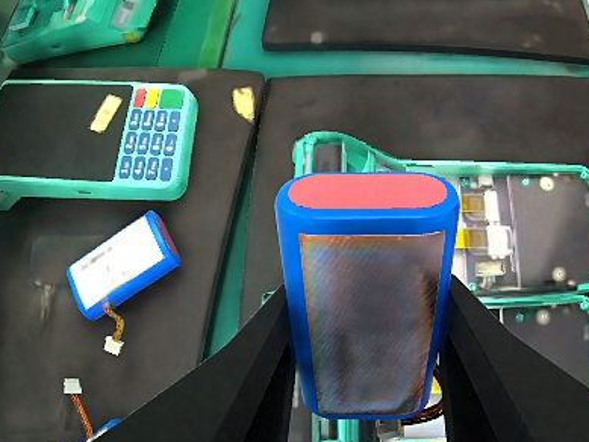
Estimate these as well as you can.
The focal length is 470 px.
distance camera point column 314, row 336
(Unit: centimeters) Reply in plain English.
Looking through the camera, point column 314, row 336 is about 10.0 centimeters away.
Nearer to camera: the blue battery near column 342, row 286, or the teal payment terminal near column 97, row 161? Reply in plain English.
Looking at the blue battery near column 342, row 286 and the teal payment terminal near column 97, row 161, what sits nearer the lens is the blue battery.
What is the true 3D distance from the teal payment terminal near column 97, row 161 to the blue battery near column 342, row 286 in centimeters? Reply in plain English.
The straight-line distance between the teal payment terminal near column 97, row 161 and the blue battery near column 342, row 286 is 21.9 centimeters.
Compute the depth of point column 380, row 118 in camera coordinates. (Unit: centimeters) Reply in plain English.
Point column 380, row 118 has a depth from the camera of 28.4 centimeters.
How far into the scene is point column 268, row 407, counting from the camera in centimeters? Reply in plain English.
The z-distance from the camera to point column 268, row 407 is 10.1 centimeters.
